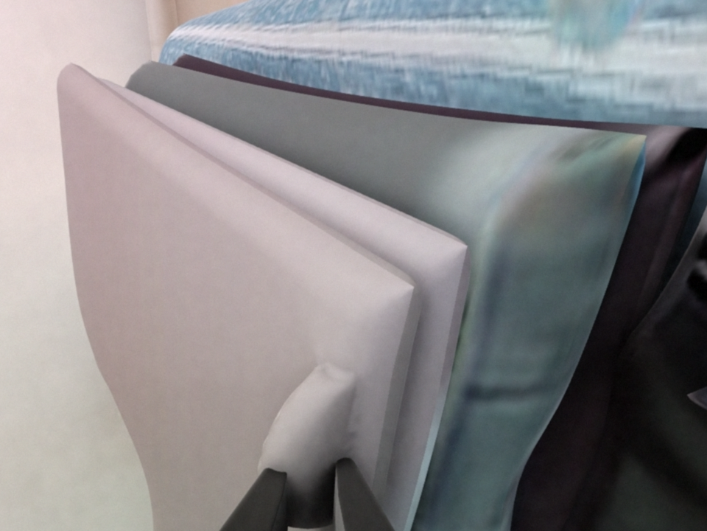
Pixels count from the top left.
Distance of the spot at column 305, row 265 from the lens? 11.1 centimetres
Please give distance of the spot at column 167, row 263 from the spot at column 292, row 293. 7.3 centimetres
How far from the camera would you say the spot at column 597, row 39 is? 17.9 centimetres
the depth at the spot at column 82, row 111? 22.8 centimetres
